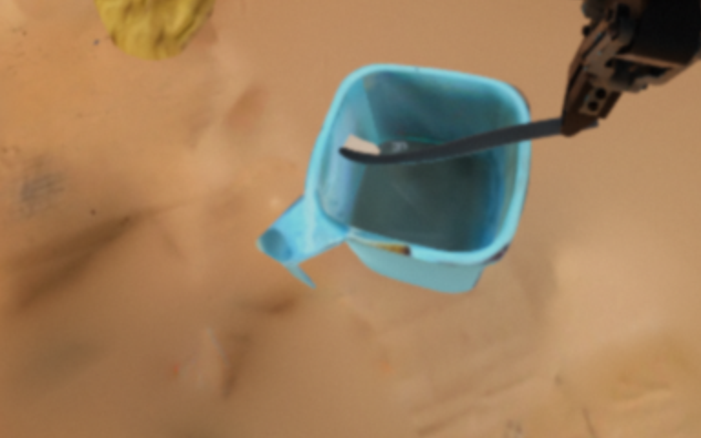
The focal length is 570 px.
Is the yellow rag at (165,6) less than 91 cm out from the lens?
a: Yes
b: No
a
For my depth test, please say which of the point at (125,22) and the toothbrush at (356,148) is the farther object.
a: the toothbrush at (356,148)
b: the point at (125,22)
b
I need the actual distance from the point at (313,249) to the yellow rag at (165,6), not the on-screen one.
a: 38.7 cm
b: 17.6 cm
a
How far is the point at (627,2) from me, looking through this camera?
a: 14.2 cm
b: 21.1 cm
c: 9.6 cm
b
